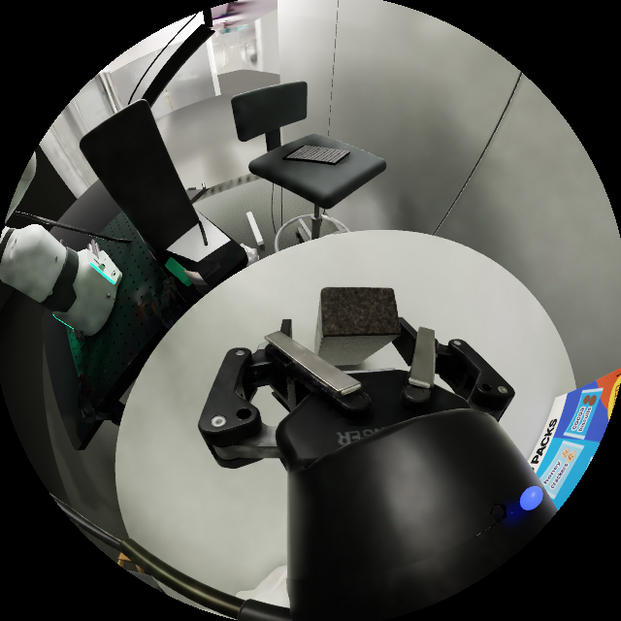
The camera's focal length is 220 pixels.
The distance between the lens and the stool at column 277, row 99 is 59.7 cm.
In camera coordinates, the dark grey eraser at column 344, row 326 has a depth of 12.4 cm.
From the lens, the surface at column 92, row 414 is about 21.5 cm away.
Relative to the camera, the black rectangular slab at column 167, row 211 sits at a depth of 31.4 cm.
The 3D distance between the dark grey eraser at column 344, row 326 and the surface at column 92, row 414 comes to 44.6 cm.
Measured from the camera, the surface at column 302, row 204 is 181.3 cm away.
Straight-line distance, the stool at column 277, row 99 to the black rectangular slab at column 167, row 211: 75.1 cm.
